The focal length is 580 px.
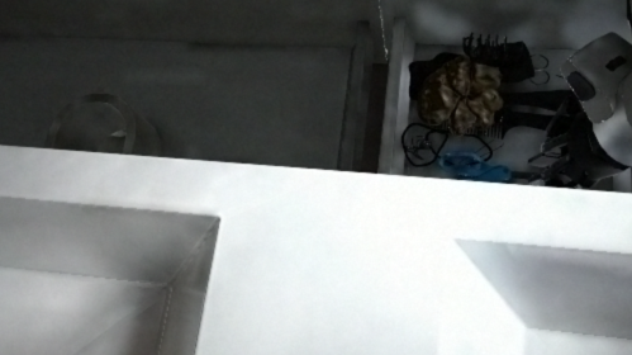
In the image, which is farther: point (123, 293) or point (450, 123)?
point (450, 123)

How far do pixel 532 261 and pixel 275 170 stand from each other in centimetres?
23.2

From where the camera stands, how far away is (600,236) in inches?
17.73

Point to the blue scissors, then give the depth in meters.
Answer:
(497, 175), 0.735 meters

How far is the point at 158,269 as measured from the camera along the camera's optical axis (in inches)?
24.01

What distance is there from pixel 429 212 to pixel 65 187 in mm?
333

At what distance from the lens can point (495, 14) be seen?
2.400 feet

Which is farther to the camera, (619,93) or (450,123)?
(450,123)

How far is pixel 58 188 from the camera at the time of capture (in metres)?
0.551

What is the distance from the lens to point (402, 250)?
47.6cm

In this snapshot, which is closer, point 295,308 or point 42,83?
point 295,308

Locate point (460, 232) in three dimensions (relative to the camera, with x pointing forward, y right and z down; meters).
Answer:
(0.472, 0.118, 0.045)

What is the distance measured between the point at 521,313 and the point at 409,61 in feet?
1.273

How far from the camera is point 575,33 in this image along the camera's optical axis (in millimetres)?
745

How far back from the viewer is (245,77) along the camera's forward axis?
0.865m

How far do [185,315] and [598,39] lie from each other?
0.462 meters

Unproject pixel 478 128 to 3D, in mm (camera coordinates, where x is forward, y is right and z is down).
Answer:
(738, 209, -63)

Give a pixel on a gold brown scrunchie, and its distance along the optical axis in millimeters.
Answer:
(443, 100), 728 millimeters

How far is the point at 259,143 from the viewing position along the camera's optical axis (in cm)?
82.9
